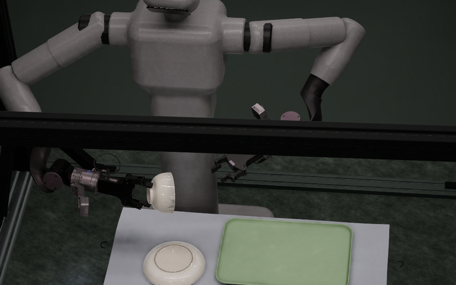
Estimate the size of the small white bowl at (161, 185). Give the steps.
Actual size ≈ 10.6 cm
Opposite edges: (160, 173), (160, 212)
Size in pixels = 212 - 173 = 39 px
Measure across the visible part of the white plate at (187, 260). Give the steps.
Actual size ≈ 17.6 cm
Opposite edges: (143, 263), (205, 263)
Size in pixels = 205 - 143 = 62 px
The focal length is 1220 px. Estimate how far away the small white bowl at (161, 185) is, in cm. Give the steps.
Distance = focal length · actual size / size in pixels = 1220 · 10.6 / 39 = 331.6 cm
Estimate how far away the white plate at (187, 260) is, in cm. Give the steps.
Distance = focal length · actual size / size in pixels = 1220 · 17.6 / 62 = 346.3 cm
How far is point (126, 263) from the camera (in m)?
3.512
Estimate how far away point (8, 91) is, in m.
3.430
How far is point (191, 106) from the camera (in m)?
3.499
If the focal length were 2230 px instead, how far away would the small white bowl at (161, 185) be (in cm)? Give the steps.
Distance = focal length · actual size / size in pixels = 2230 · 10.6 / 39 = 606.1 cm
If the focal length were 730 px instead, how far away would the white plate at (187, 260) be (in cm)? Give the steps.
Distance = focal length · actual size / size in pixels = 730 · 17.6 / 62 = 207.2 cm
